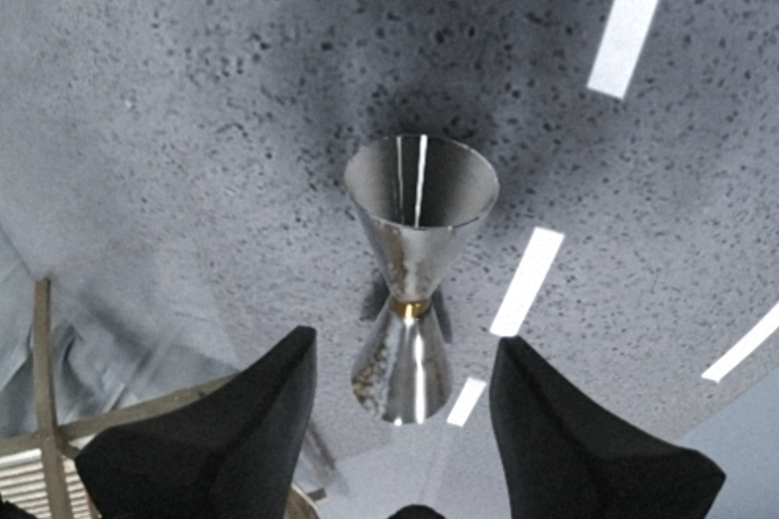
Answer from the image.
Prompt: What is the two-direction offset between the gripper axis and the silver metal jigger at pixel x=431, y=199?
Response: Right by 0.8 centimetres and up by 3.6 centimetres

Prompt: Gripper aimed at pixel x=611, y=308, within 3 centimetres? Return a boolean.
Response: False

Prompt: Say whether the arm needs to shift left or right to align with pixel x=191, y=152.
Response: Left

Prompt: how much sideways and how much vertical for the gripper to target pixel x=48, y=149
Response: Left by 21.8 centimetres and up by 5.2 centimetres

